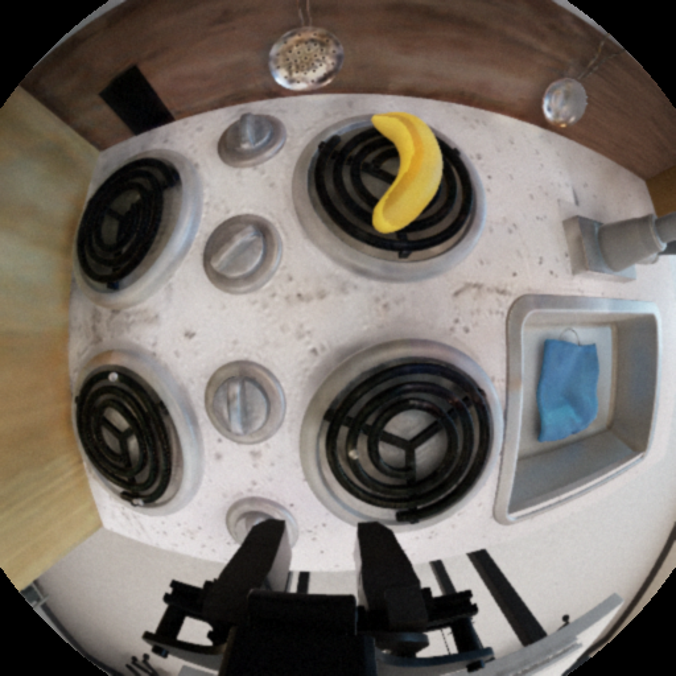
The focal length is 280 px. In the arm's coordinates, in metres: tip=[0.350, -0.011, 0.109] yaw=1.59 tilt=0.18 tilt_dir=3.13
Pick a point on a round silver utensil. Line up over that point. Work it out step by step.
Round silver utensil: pixel (288, 46)
Going straight down, the gripper lands at: (327, 472)
Offset right in the image ≈ -0.025 m
Offset up in the image ≈ 0.271 m
Image right, in the arm's axes = (cos(yaw), sin(yaw)) = (cos(1.59), sin(1.59)) = (-0.019, 1.000)
Image up, in the arm's axes = (-sin(yaw), cos(yaw)) = (-1.000, -0.019)
Move = offset right · image right + offset up · image up = -0.025 · (-0.019, 1.000) + 0.271 · (-1.000, -0.019) = (-0.271, -0.030) m
Target = tip + move = (0.350, -0.011) + (-0.271, -0.030) = (0.079, -0.041) m
Distance to move = √((-0.271)² + (-0.030)²) = 0.273 m
Lined up before the move (within 0.02 m)? 0.273 ≥ 0.02, so no
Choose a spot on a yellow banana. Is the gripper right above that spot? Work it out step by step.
Yellow banana: pixel (408, 188)
Going straight down, the gripper lands at: (327, 472)
Offset right in the image ≈ 0.043 m
Offset up in the image ≈ 0.157 m
Image right, in the arm's axes = (cos(yaw), sin(yaw)) = (cos(1.59), sin(1.59)) = (-0.019, 1.000)
Image up, in the arm's axes = (-sin(yaw), cos(yaw)) = (-1.000, -0.019)
Move = offset right · image right + offset up · image up = 0.043 · (-0.019, 1.000) + 0.157 · (-1.000, -0.019) = (-0.158, 0.040) m
Target = tip + move = (0.350, -0.011) + (-0.158, 0.040) = (0.192, 0.029) m
Distance to move = √((-0.158)² + 0.040²) = 0.163 m
Lined up (within 0.02 m)? 0.163 ≥ 0.02, so no
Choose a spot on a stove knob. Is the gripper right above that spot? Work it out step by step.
Stove knob: pixel (250, 412)
Going straight down, the gripper lands at: (327, 472)
Offset right in the image ≈ -0.045 m
Offset up in the image ≈ 0.038 m
Image right, in the arm's axes = (cos(yaw), sin(yaw)) = (cos(1.59), sin(1.59)) = (-0.019, 1.000)
Image up, in the arm's axes = (-sin(yaw), cos(yaw)) = (-1.000, -0.019)
Move = offset right · image right + offset up · image up = -0.045 · (-0.019, 1.000) + 0.038 · (-1.000, -0.019) = (-0.037, -0.046) m
Target = tip + move = (0.350, -0.011) + (-0.037, -0.046) = (0.313, -0.057) m
Distance to move = √((-0.037)² + (-0.046)²) = 0.059 m
Lined up (within 0.02 m)? 0.059 ≥ 0.02, so no
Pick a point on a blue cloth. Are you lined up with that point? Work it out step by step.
Blue cloth: pixel (567, 366)
Going straight down, the gripper lands at: (327, 472)
Offset right in the image ≈ 0.247 m
Offset up in the image ≈ 0.052 m
Image right, in the arm's axes = (cos(yaw), sin(yaw)) = (cos(1.59), sin(1.59)) = (-0.019, 1.000)
Image up, in the arm's axes = (-sin(yaw), cos(yaw)) = (-1.000, -0.019)
Move = offset right · image right + offset up · image up = 0.247 · (-0.019, 1.000) + 0.052 · (-1.000, -0.019) = (-0.057, 0.246) m
Target = tip + move = (0.350, -0.011) + (-0.057, 0.246) = (0.293, 0.235) m
Distance to move = √((-0.057)² + 0.246²) = 0.253 m
Lined up (within 0.02 m)? 0.253 ≥ 0.02, so no
